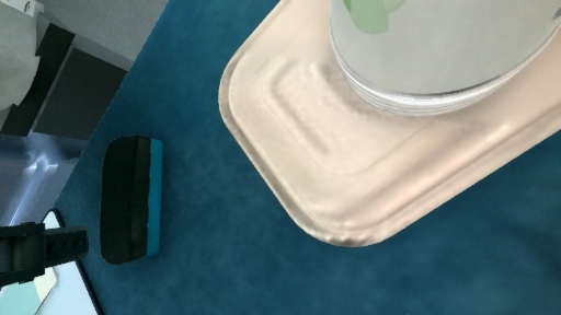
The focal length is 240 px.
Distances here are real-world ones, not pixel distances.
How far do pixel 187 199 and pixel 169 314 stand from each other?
0.324 ft

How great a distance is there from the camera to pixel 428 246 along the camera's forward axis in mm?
134

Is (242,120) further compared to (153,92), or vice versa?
(153,92)

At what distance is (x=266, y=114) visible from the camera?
0.130 m

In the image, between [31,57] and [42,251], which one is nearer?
[42,251]

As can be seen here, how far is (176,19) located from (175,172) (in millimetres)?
158

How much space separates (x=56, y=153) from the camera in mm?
428

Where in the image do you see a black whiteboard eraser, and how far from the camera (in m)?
(130, 166), 0.205 m

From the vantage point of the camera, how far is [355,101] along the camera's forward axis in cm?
11.0

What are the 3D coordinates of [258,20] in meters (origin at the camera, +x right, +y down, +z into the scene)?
(-0.019, -0.116, 0.201)

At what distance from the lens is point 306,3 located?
0.128 m

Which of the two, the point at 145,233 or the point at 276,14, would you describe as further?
the point at 145,233

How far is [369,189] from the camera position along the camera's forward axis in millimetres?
104

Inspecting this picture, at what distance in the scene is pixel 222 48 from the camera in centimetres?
21.3

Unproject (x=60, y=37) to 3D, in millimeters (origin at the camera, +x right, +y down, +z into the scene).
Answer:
(-295, -161, 318)

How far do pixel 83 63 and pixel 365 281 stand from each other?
17.59 inches

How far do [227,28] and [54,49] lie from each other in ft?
0.922

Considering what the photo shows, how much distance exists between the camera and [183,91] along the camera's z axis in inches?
8.94
